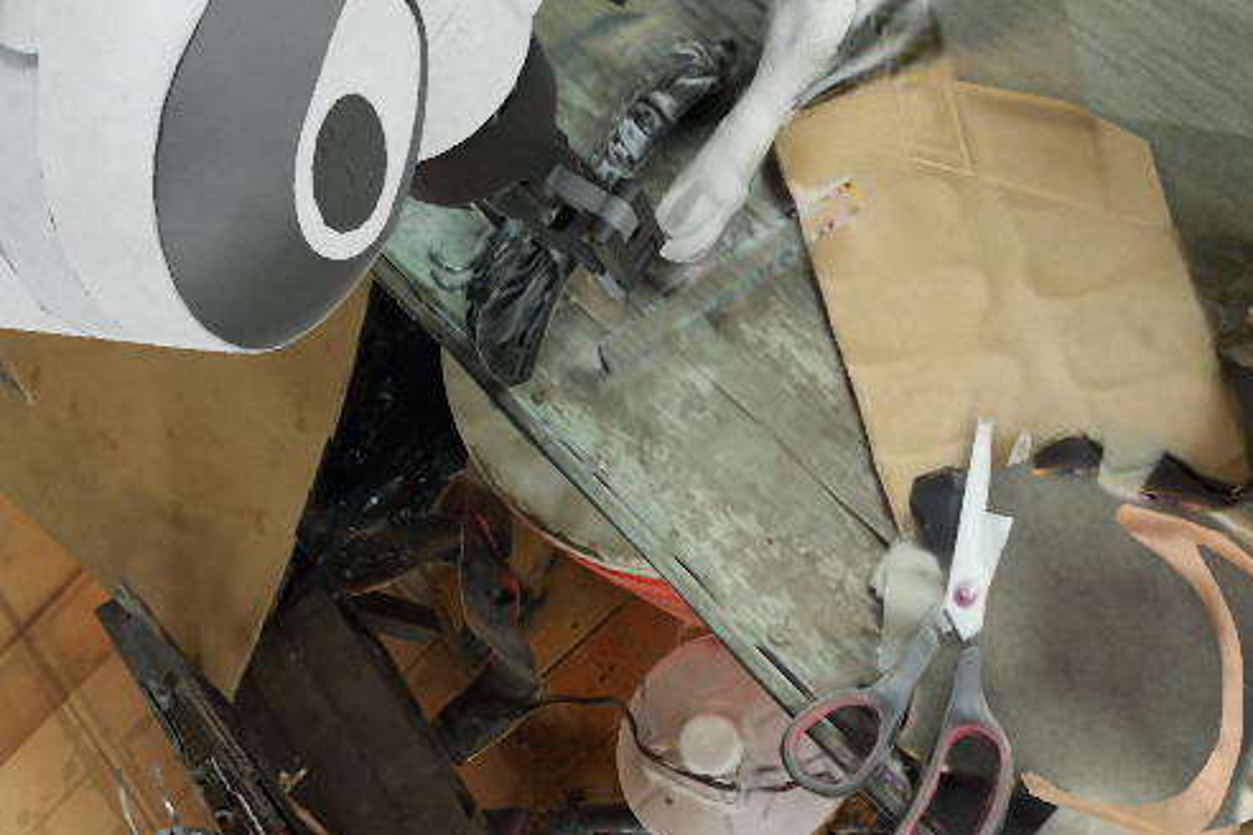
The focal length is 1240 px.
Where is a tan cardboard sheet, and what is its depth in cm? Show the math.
Position in the image: (1017, 316)
Edge pixels: (840, 347), (1176, 240)
Size in the image = √((1176 − 840)² + (347 − 240)²) = 353 px
Physical size ≈ 13.8 cm
Distance from the camera = focal length × physical size ÷ size in the image = 1240 × 13.8 ÷ 353 = 48.5 cm
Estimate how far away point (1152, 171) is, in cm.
50.7
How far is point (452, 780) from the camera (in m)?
0.959
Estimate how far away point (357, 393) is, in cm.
94.7
